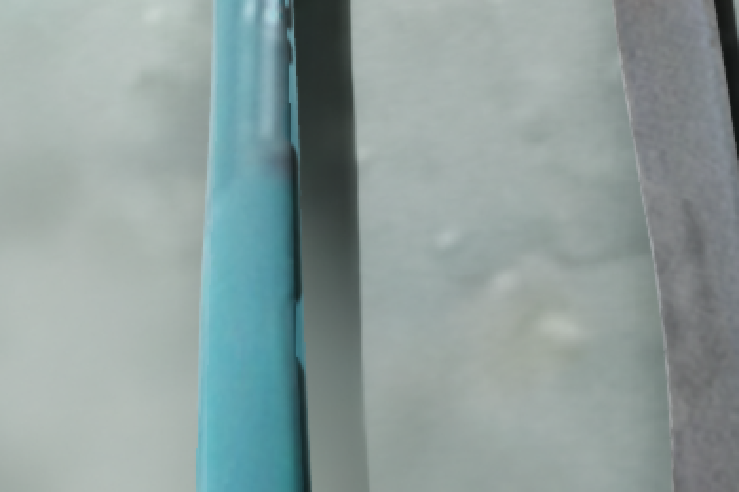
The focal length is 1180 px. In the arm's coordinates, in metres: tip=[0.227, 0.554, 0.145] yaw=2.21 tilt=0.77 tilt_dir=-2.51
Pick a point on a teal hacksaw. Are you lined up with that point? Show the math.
Teal hacksaw: pixel (690, 75)
Where the gripper would land if it went straight down: (339, 350)
Offset right in the picture ≈ 0.076 m
Offset up in the picture ≈ 0.056 m
Picture right, in the arm's axes = (cos(yaw), sin(yaw)) = (cos(2.21), sin(2.21)) = (-0.597, 0.803)
Picture up, in the arm's axes = (-sin(yaw), cos(yaw)) = (-0.803, -0.597)
Move = offset right × picture right + offset up × picture up = 0.076 × (-0.597, 0.803) + 0.056 × (-0.803, -0.597) = (-0.090, 0.028) m
New position = tip + move = (0.227, 0.554) + (-0.090, 0.028) = (0.137, 0.582) m
Distance to move = √((-0.090)² + 0.028²) = 0.094 m
Lined up (within 0.02 m)? 0.094 ≥ 0.02, so no
